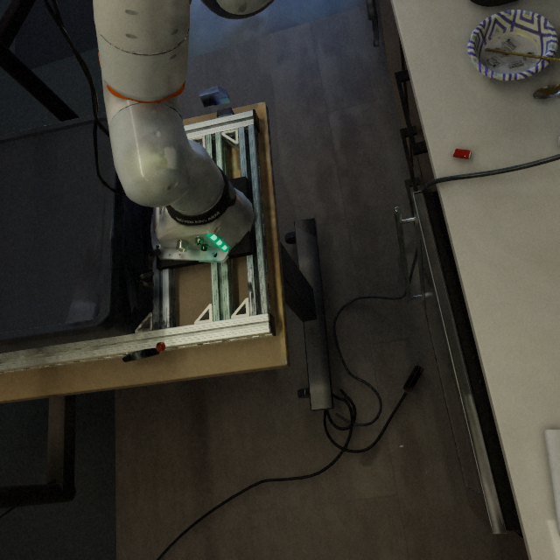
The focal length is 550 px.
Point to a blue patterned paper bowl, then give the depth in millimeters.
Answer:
(518, 23), 1027 millimeters

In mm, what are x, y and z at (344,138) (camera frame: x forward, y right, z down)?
(2073, 241, -531)

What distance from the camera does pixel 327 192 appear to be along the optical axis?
2.020 meters

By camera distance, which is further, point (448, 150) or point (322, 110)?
point (322, 110)

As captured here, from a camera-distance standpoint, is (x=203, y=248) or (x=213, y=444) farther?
(x=213, y=444)

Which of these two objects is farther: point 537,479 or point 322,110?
point 322,110

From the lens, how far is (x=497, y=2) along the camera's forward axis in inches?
41.84

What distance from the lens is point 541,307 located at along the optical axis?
2.891ft

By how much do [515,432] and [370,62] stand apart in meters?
1.698

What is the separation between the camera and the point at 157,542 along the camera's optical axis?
1.789 meters

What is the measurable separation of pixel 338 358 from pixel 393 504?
0.469 m

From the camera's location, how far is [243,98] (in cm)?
225.8

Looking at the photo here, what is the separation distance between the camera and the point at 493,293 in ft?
2.978

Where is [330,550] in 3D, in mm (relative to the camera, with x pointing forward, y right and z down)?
(1645, 150, 807)

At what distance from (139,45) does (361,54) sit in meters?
1.735

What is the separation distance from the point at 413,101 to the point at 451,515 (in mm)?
1152

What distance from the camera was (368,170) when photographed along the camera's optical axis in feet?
6.575

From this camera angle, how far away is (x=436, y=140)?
3.349ft
